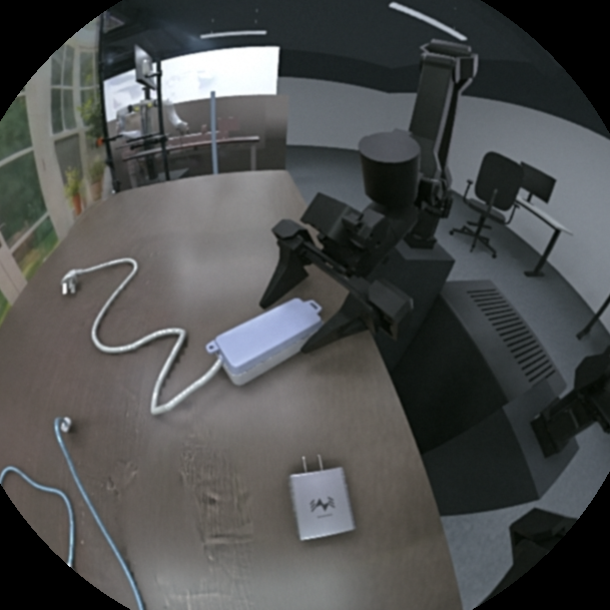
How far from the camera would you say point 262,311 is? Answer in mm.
Roughly 299 mm.

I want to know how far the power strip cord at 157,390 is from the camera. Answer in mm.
I'd say 201 mm.

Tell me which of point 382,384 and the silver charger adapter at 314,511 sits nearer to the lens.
I'd say the silver charger adapter at 314,511.

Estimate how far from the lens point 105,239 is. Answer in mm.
I'd say 421 mm.

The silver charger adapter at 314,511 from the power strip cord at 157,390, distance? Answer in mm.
My estimate is 181 mm.

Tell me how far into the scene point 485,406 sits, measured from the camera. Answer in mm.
Its depth is about 361 mm.

